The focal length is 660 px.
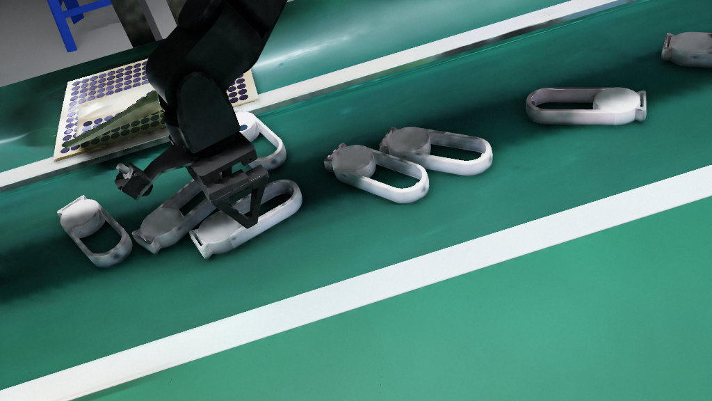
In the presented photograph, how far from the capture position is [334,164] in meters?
0.825

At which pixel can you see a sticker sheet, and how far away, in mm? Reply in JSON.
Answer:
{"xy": [112, 105], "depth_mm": 1047}

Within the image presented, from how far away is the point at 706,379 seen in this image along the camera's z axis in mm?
542

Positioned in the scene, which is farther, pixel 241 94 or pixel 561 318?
pixel 241 94

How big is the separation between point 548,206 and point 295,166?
332 mm

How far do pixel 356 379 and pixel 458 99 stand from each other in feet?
1.485

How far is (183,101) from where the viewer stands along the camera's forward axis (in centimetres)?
62.8

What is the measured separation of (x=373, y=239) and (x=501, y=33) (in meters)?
0.434

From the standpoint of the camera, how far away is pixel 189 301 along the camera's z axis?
2.410 ft

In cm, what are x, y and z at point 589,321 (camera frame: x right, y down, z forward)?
(21.5, 11.1, 60.4)

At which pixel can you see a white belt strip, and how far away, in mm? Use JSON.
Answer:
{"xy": [526, 26], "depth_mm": 992}

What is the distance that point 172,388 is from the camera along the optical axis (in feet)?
2.112

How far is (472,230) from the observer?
2.385ft

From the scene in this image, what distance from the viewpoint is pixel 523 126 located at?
2.753 ft

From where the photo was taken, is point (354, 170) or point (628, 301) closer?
point (628, 301)

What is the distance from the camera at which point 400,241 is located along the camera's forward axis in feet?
2.414

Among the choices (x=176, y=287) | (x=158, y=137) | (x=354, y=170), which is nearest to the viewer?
(x=176, y=287)

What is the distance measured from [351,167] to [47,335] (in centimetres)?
40.0

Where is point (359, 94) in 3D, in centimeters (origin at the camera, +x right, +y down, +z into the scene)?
(0.5, -15.7, 96.9)
